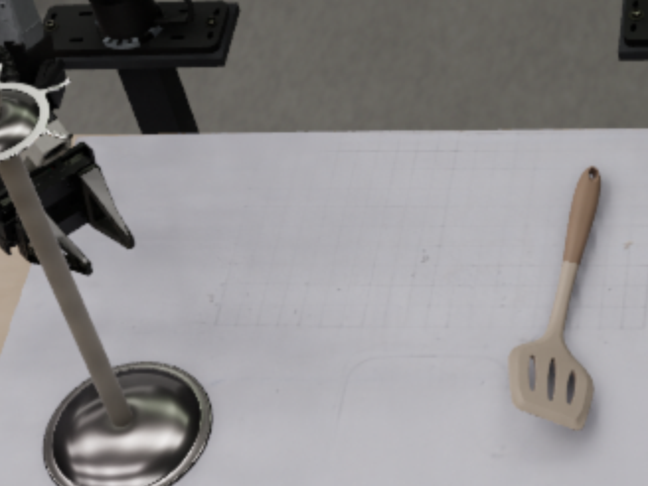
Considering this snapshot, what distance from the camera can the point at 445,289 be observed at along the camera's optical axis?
70.57 inches

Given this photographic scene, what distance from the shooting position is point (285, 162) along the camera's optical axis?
76.23 inches

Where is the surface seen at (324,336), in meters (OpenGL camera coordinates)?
(0.001, -0.084, -1.785)

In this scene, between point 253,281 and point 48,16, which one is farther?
point 48,16

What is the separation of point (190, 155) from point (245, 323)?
23.1 cm

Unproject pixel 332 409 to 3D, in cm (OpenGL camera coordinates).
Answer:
(0.8, -14.5, -173.0)

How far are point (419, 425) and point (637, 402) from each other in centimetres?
18.7

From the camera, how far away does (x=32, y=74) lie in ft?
5.831

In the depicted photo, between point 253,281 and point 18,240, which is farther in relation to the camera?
point 253,281

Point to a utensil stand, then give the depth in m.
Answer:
[119, 421], 1.733 m

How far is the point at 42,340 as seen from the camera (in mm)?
1850

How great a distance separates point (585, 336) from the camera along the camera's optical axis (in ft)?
5.661

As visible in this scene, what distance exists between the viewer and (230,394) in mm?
1764

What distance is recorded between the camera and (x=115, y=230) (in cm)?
170.9

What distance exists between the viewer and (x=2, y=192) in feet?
5.545

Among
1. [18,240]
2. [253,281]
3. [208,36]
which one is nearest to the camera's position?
[18,240]

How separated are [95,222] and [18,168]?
0.236 meters

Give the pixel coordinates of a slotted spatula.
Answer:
(575, 419)

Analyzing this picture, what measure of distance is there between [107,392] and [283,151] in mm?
357
